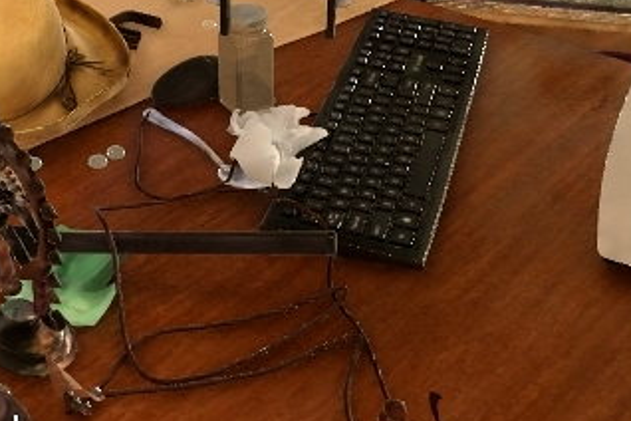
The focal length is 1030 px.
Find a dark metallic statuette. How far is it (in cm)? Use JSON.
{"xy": [34, 322], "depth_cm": 75.8}
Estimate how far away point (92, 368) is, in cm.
75.9
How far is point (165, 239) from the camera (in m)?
0.809
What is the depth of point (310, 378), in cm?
74.2
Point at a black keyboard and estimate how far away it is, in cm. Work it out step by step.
Location: (366, 175)
Endpoints: (317, 116), (455, 154)
Size in the image = sqrt((455 - 317)^2 + (154 - 116)^2) = 143 px
True size: about 13.7 cm
Depth = focal length * true size / size in the image = 1030 * 13.7 / 143 = 98.7 cm
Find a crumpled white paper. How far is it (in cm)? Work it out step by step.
Location: (258, 138)
Endpoints: (245, 172), (292, 105)
Size in the image = sqrt((292 - 245)^2 + (172 - 105)^2) = 82 px
True size: about 7.1 cm
Depth = focal length * true size / size in the image = 1030 * 7.1 / 82 = 89.2 cm
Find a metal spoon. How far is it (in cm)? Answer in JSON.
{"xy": [237, 181], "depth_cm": 95.5}
